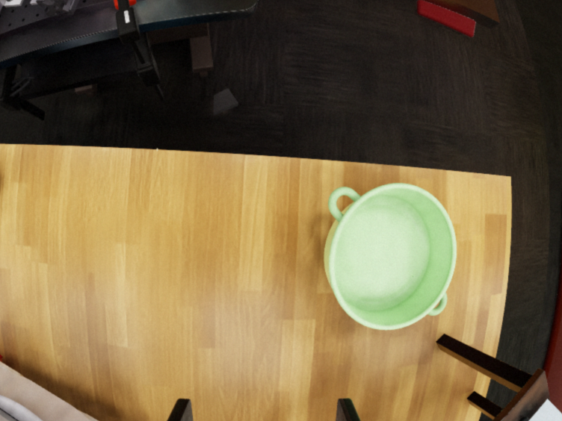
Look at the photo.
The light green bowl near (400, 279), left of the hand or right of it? Right
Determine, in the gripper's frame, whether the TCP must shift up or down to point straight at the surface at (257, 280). Up
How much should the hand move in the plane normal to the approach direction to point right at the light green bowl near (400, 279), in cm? 16.2 cm to the right, 1.2 cm up
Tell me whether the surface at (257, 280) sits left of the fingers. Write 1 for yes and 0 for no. 1
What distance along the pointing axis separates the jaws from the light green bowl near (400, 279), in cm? About 22.2 cm
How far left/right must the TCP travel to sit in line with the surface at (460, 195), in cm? 27.8 cm to the right
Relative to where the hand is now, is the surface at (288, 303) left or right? Right
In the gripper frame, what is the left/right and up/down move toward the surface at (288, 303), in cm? 2.4 cm to the right, 1.3 cm down
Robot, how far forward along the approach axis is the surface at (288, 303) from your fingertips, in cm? About 23.1 cm
